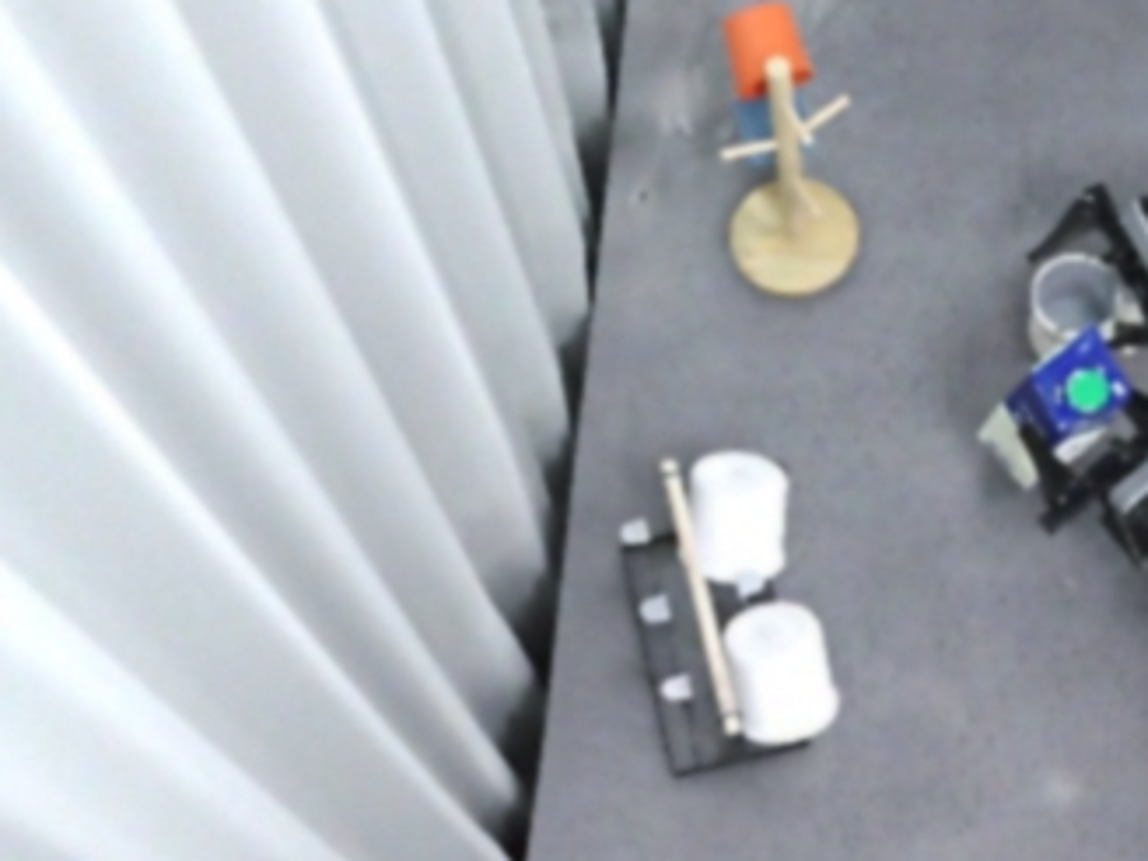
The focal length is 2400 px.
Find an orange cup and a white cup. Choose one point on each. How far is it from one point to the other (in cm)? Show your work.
Orange cup: pixel (771, 36), depth ≈ 215.1 cm
White cup: pixel (792, 705), depth ≈ 207.6 cm
Offset in the image plane ≈ 58.7 cm
Depth offset = 215.1 - 207.6 = 7.5 cm
Distance = √(offset in the image plane² + depth offset²) = √(58.7² + 7.5²) = 59.2 cm
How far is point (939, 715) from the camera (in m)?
2.20
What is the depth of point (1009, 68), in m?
2.47
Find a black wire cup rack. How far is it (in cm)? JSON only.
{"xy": [677, 502], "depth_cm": 211.1}
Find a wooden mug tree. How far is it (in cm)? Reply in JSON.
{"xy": [771, 239], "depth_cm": 238.8}
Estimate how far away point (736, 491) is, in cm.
212.2
